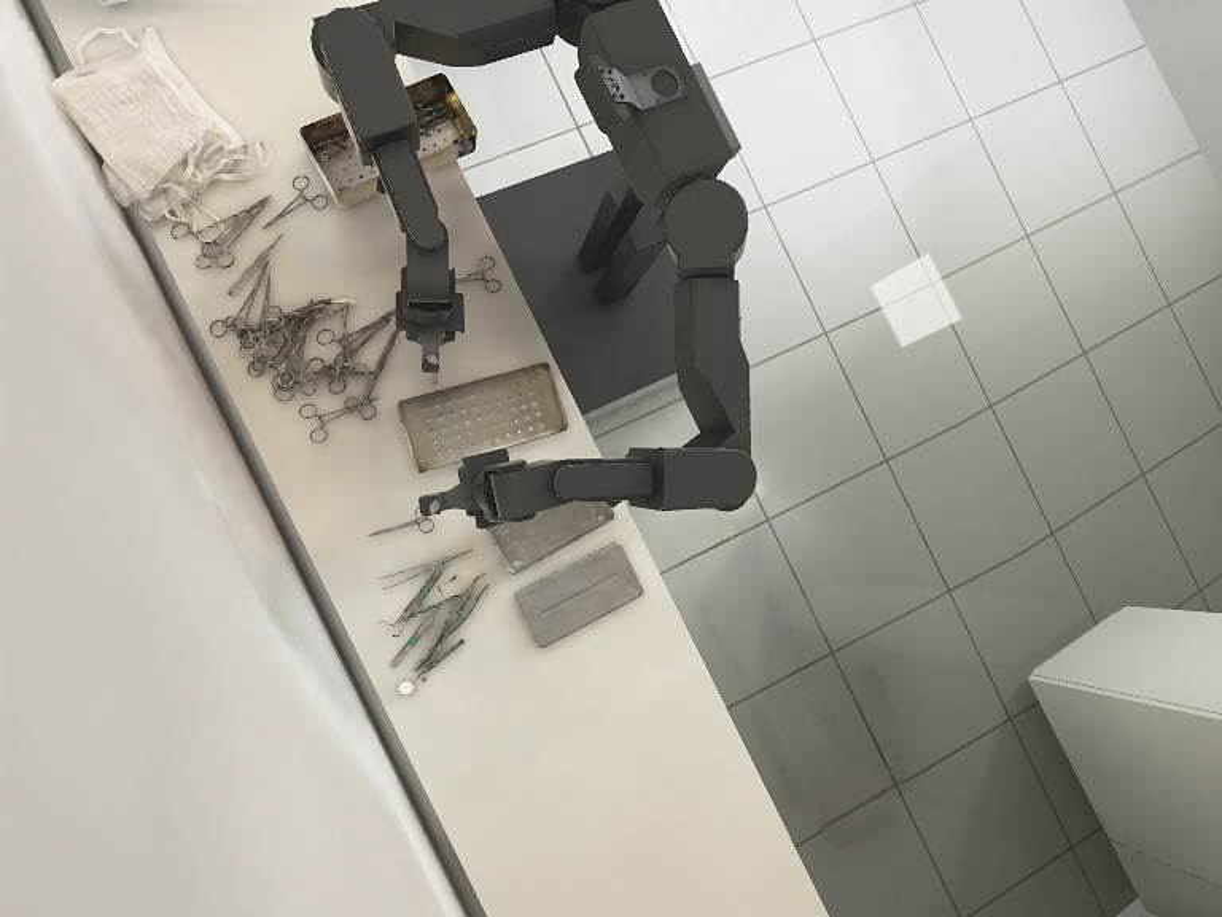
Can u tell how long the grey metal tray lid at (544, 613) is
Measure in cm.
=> 20
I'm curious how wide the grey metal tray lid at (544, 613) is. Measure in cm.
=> 10
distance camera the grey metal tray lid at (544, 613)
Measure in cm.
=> 120
